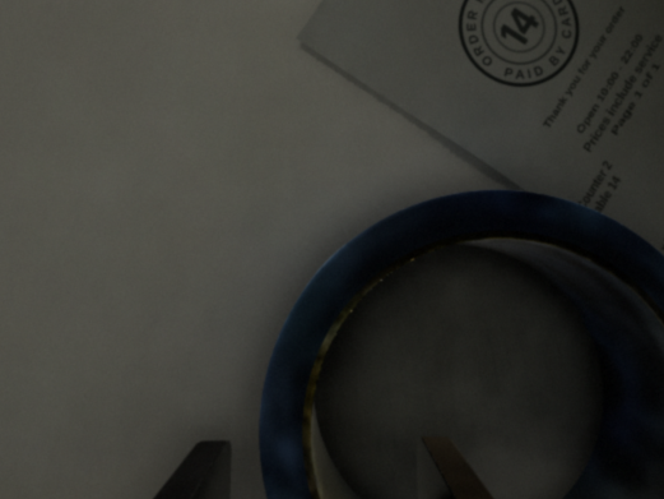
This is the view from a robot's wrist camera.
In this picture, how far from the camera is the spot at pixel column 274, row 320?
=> About 96 millimeters.
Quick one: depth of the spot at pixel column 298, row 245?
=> Maybe 97 millimeters.
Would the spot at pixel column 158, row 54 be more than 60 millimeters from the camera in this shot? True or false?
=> True
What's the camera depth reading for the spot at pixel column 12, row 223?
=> 95 millimeters.
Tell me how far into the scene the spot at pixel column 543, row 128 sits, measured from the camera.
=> It's roughly 98 millimeters from the lens.
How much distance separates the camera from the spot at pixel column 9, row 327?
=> It's roughly 94 millimeters from the lens.
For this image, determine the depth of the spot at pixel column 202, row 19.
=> Close to 98 millimeters.
